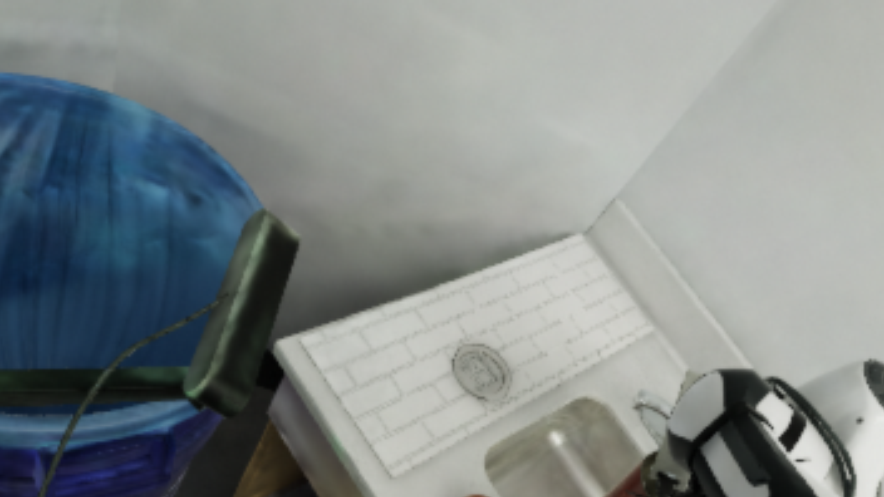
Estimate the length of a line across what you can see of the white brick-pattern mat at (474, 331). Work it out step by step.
Actual span ≈ 21.8 cm
Endpoints: (447, 284), (517, 406)
Span in pixels = sqrt((517 - 447)^2 + (406 - 284)^2) = 141 px
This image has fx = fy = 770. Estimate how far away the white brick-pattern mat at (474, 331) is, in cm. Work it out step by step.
Distance from the camera = focal length * actual span / span in pixels = 770 * 21.8 / 141 = 119.0 cm
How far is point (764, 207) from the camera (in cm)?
115.2
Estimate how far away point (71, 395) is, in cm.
58.7
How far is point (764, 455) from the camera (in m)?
0.501
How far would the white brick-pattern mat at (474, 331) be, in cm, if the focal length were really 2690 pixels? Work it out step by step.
Distance from the camera = focal length * actual span / span in pixels = 2690 * 21.8 / 141 = 415.9 cm
